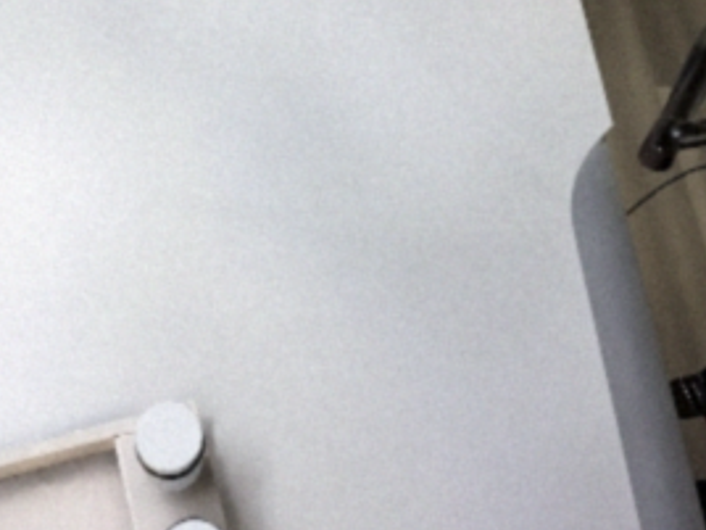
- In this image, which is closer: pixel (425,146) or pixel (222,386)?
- pixel (222,386)
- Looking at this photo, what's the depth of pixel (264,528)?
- 35.2 centimetres
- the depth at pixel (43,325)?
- 35.9 centimetres
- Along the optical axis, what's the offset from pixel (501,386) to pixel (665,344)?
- 83.1 centimetres
